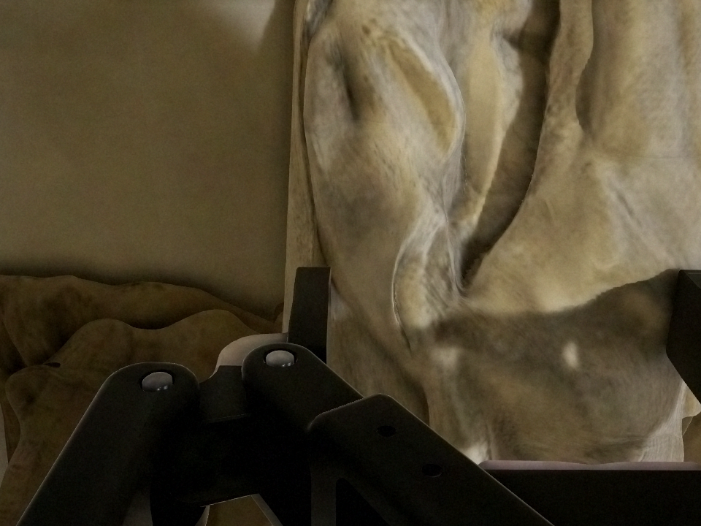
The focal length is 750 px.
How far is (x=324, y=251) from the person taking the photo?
7.99 inches

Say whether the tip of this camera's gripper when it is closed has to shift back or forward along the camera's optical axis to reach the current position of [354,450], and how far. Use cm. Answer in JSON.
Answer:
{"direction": "back", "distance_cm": 8.1}

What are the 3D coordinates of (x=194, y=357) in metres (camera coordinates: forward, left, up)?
(0.220, 0.046, -0.028)

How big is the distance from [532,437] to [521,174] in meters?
0.068

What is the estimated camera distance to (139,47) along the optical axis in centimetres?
22.4

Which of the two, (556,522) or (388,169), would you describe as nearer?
(556,522)

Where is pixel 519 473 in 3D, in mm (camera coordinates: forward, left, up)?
(97, -22, -27)

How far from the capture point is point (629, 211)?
16.6 cm

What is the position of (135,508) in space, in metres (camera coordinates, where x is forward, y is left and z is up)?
(0.092, 0.026, -0.030)

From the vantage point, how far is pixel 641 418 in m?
0.176

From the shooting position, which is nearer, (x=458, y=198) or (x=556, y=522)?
(x=556, y=522)

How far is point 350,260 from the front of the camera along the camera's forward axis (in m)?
0.189

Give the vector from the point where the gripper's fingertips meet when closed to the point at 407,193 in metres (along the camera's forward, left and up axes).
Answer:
(0.008, 0.019, 0.023)

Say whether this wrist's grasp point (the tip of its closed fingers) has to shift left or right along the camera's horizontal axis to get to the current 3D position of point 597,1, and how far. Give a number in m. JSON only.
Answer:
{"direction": "right", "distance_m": 0.026}

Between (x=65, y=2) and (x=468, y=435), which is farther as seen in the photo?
(x=65, y=2)

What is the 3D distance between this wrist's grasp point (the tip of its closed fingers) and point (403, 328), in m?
0.023

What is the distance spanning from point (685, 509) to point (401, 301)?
0.305 feet

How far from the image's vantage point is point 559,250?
0.172 meters

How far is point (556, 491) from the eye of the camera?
94 mm

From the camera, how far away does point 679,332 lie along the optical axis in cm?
16.1

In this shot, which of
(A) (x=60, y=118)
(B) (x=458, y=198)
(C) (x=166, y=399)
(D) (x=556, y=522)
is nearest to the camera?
(D) (x=556, y=522)

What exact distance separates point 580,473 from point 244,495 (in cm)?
5.3

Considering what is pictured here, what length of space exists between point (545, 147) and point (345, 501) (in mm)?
115

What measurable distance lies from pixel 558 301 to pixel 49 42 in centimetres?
16.5

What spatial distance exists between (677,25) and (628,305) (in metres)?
0.065

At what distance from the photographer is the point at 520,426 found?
0.188 m

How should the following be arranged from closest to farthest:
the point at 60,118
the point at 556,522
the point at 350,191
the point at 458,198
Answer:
the point at 556,522
the point at 350,191
the point at 458,198
the point at 60,118
